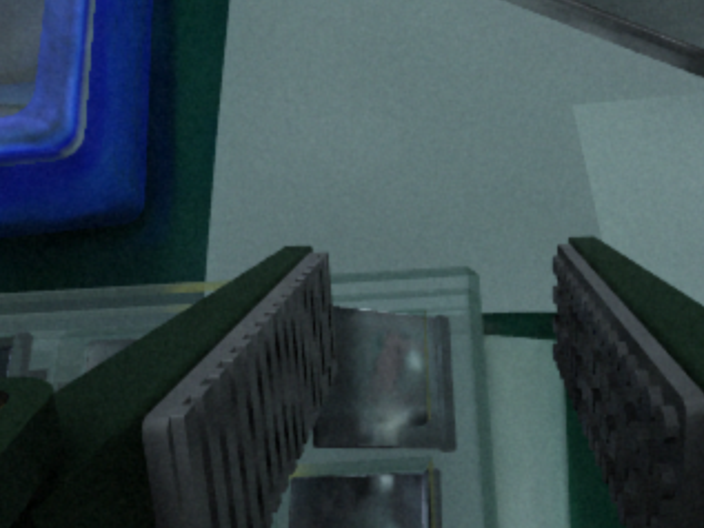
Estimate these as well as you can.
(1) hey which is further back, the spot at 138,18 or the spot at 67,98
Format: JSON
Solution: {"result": "spot at 138,18"}
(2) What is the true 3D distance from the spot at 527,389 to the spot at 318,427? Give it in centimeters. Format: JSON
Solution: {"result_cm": 6.6}
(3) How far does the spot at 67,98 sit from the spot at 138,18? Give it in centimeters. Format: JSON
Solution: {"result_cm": 7.0}
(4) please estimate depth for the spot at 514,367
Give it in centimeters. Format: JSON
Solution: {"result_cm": 16.9}
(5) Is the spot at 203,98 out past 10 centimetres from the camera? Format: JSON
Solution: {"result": true}
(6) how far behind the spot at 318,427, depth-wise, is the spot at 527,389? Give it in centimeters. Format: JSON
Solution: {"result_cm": 4.4}
